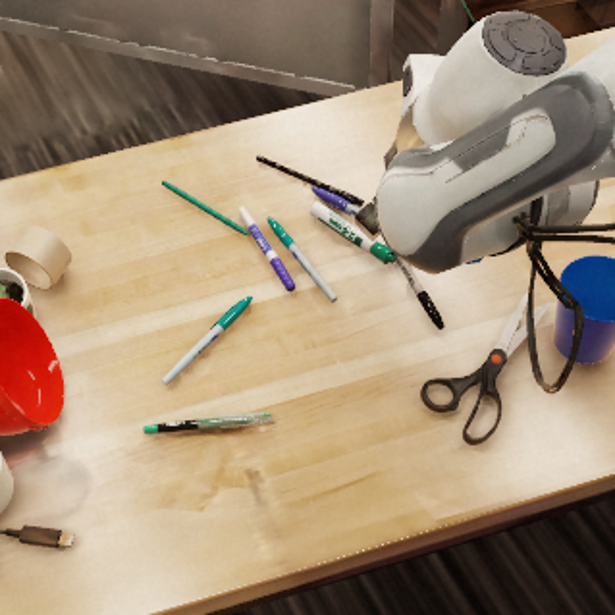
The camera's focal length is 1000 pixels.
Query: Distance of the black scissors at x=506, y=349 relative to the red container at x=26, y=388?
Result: 0.513 m
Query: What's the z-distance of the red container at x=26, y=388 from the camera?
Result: 1.064 m
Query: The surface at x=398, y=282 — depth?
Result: 1.134 m
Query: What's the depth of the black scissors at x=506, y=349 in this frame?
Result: 1.068 m
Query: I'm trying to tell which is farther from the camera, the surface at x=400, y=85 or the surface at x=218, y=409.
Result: the surface at x=400, y=85
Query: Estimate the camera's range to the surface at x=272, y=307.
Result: 1.120 m
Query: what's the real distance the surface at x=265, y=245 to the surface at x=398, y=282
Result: 0.158 m
